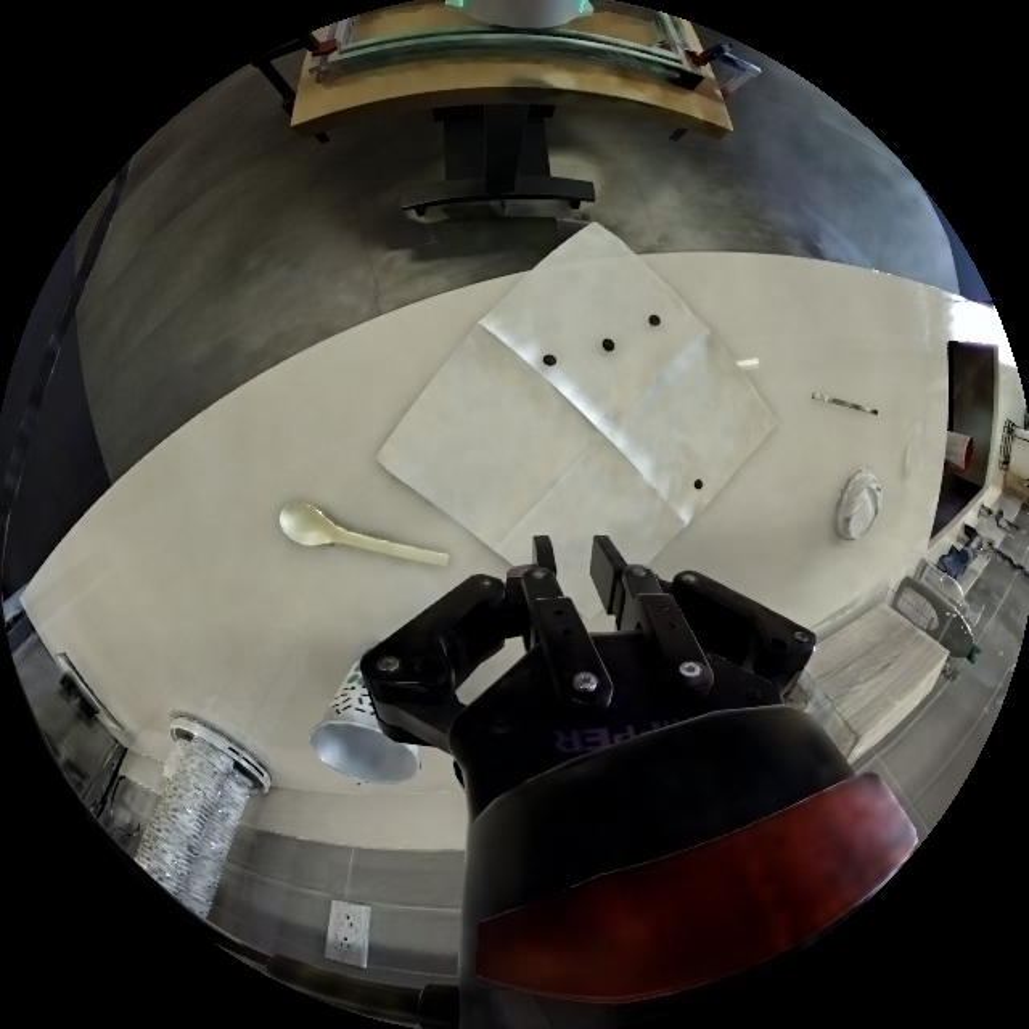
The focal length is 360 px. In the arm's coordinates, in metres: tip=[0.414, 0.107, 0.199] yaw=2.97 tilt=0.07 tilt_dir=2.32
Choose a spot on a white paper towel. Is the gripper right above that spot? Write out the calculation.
White paper towel: at (608, 449)
Going straight down, the gripper lands at: (540, 488)
Gap right in the image: about 0.049 m
Gap up in the image: about 0.031 m
Image right, in the arm's axes = (cos(yaw), sin(yaw)) = (cos(2.97), sin(2.97)) = (-0.985, 0.171)
Image up, in the arm's axes = (-sin(yaw), cos(yaw)) = (-0.171, -0.985)
Move = gap right * image right + gap up * image up = 0.049 * (-0.985, 0.171) + 0.031 * (-0.171, -0.985) = (-0.054, -0.022) m
New position = tip + move = (0.414, 0.107) + (-0.054, -0.022) = (0.360, 0.085) m
Length of the move = sqrt((-0.054)^2 + (-0.022)^2) = 0.058 m
Lined up (within 0.02 m)? 0.058 >= 0.02, so no
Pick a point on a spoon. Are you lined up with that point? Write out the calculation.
Spoon: at (317, 528)
Going straight down, the gripper lands at: (540, 488)
Gap right in the image: about -0.181 m
Gap up in the image: about -0.030 m
Image right, in the arm's axes = (cos(yaw), sin(yaw)) = (cos(2.97), sin(2.97)) = (-0.985, 0.171)
Image up, in the arm's axes = (-sin(yaw), cos(yaw)) = (-0.171, -0.985)
Move = gap right * image right + gap up * image up = -0.181 * (-0.985, 0.171) + (-0.030) * (-0.171, -0.985) = (0.183, -0.001) m
New position = tip + move = (0.414, 0.107) + (0.183, -0.001) = (0.597, 0.106) m
Length of the move = sqrt(0.183^2 + (-0.001)^2) = 0.183 m
Lined up (within 0.02 m)? 0.183 >= 0.02, so no
